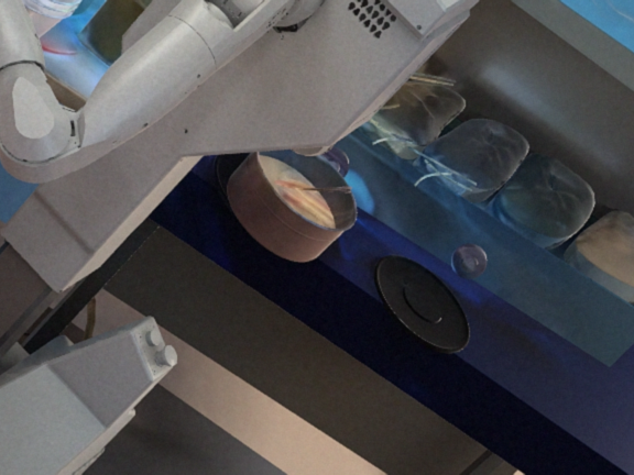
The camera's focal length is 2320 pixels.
Question: Say the depth of the spot at 104,13.
Answer: The spot at 104,13 sits about 4.44 metres away.

Question: Any idea how far the spot at 246,102 is from the spot at 349,199?
Answer: Just about 0.70 metres.

Question: Depth estimate for the spot at 10,306, please.
Answer: The camera is 4.21 metres from the spot at 10,306.

Question: The spot at 57,0 is how far from the spot at 35,366?
Answer: 0.67 metres

Question: Which one is closer up, the spot at 345,186 or the spot at 246,102?
Answer: It looks like the spot at 246,102 is nearer.

Question: From the camera, how far is the spot at 349,199?
Answer: Looks like 4.52 metres.

